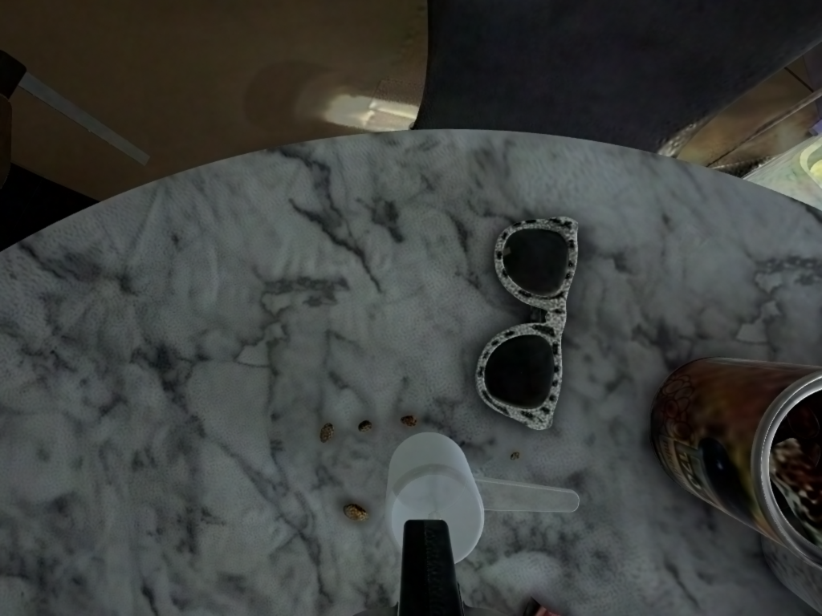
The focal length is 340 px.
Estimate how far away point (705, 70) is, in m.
0.399
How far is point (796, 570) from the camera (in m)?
0.174
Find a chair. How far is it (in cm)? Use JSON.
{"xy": [791, 110], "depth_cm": 74.6}
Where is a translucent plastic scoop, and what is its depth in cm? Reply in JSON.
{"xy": [450, 488], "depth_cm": 14.9}
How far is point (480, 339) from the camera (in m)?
0.201
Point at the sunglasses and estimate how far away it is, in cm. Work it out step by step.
Pixel: (510, 389)
Edges: (512, 417), (541, 219)
Apparent span = sqrt((541 - 512)^2 + (417 - 219)^2) = 200 px
Actual span: about 11.4 cm
Depth = focal length * actual span / apparent span = 340 * 11.4 / 200 = 19.4 cm
